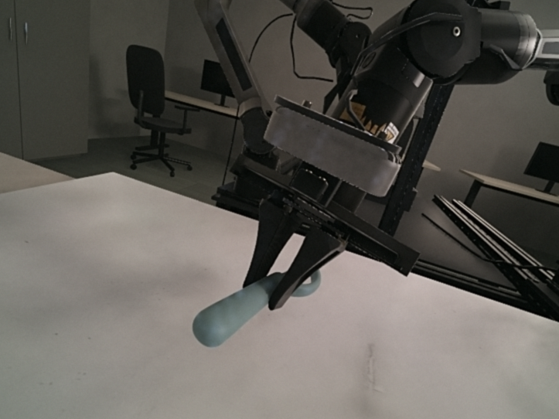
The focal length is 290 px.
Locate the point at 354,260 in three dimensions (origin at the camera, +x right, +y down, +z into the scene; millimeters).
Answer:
(122, 82, 473)

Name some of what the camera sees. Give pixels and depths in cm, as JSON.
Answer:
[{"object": "teal peeler", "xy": [235, 306], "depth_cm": 19.3}]

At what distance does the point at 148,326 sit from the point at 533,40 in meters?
0.394

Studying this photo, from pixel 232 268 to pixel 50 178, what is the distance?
40.9 centimetres

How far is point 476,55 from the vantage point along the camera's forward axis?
21.5 centimetres

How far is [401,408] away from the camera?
9.45 inches

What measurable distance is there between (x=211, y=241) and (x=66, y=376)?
23.3cm

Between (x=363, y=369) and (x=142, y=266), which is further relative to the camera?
(x=142, y=266)

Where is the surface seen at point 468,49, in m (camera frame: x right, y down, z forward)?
(0.139, -0.118, 0.211)

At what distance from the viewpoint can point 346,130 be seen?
0.146 m

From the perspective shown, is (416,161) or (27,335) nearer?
(27,335)

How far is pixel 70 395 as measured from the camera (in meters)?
0.194

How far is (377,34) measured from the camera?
9.22 inches

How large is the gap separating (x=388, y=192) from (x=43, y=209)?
2.742 feet

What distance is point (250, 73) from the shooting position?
49.6cm

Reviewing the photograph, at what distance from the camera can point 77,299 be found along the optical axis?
0.269 metres

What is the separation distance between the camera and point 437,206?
1116 millimetres

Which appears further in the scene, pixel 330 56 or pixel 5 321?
pixel 330 56
